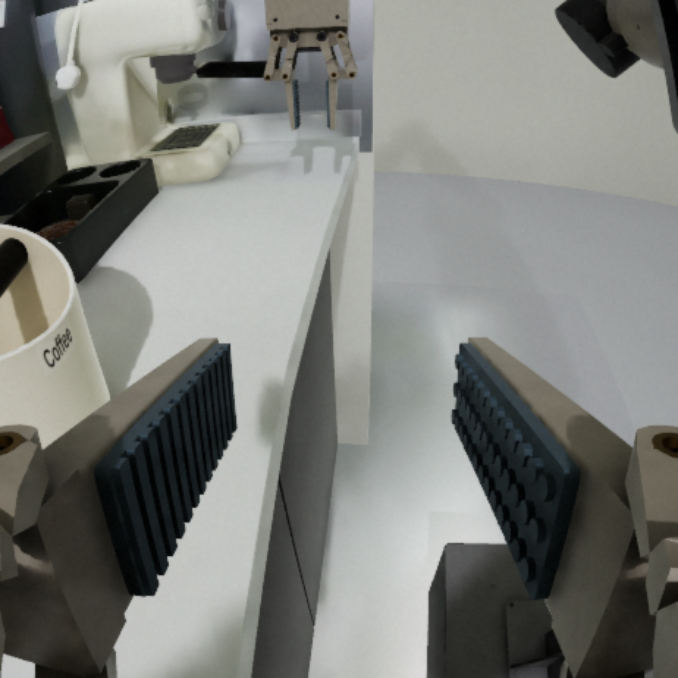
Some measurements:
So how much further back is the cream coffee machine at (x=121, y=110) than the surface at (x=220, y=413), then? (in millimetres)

How much farther the cream coffee machine at (x=121, y=110) is than the surface at (x=220, y=413) from the camera: 509 millimeters.

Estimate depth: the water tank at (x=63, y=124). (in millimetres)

The z-distance from the camera to the water tank at (x=63, y=124) is 597 millimeters.

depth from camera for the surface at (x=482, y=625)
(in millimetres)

Seen from the camera, the surface at (x=482, y=625) lies at a depth of 707 millimeters.

